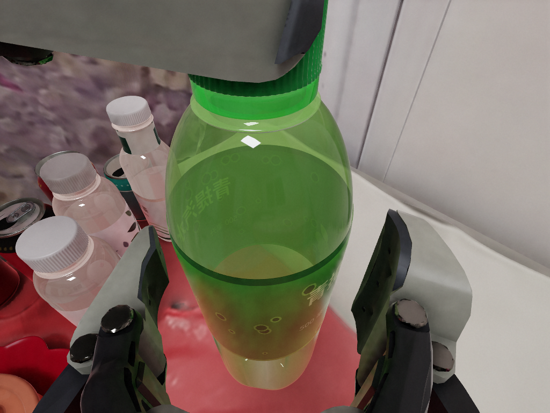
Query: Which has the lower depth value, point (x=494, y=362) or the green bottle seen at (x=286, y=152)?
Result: The green bottle seen at (x=286, y=152).
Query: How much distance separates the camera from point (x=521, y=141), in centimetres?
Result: ~38.6 cm.
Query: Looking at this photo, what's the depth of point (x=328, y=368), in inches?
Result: ~12.3 in.
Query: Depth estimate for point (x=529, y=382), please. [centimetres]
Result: ~30.6 cm.
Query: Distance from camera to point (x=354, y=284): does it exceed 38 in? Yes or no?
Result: No.
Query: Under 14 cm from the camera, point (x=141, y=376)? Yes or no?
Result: Yes.
